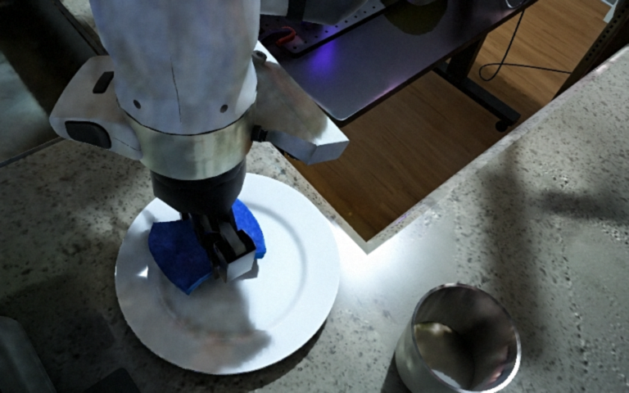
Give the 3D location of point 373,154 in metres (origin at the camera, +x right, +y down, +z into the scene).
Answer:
(0.223, -0.158, 1.749)

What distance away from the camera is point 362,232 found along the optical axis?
61.00 inches

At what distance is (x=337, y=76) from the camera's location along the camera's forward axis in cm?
79.6

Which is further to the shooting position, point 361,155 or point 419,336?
point 361,155

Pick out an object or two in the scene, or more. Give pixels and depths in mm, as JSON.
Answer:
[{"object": "small steel cup", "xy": [485, 344], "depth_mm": 439}]

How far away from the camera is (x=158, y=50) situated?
224 mm

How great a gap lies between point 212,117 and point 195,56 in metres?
0.05

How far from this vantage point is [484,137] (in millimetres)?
1868

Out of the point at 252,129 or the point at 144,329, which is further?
the point at 144,329

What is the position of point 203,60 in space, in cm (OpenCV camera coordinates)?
(-5.6, -6.8, 23.4)

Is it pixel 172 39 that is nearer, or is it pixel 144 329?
pixel 172 39

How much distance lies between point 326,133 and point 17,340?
0.988 feet

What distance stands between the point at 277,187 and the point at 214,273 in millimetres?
128

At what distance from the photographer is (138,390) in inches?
16.17

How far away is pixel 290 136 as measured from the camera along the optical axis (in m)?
0.34

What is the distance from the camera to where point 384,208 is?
1.62m

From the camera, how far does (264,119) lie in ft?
1.15

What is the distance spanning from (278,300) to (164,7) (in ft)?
1.06
